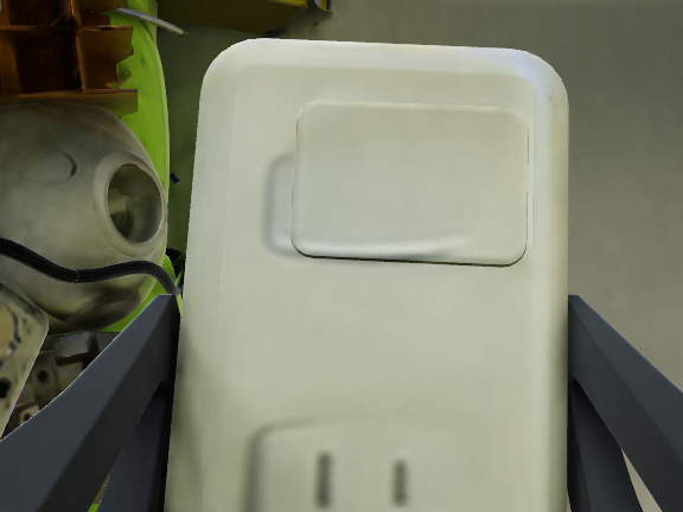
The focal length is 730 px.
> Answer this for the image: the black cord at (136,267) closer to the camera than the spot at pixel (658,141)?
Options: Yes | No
Yes
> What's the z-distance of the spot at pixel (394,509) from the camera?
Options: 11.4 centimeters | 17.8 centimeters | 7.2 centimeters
11.4 centimeters
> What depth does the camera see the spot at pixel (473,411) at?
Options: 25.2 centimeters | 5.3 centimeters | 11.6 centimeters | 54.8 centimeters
11.6 centimeters
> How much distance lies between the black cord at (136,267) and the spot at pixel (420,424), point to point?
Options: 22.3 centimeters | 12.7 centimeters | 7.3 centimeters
22.3 centimeters
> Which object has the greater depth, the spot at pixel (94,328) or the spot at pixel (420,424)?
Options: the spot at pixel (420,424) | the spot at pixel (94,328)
the spot at pixel (94,328)
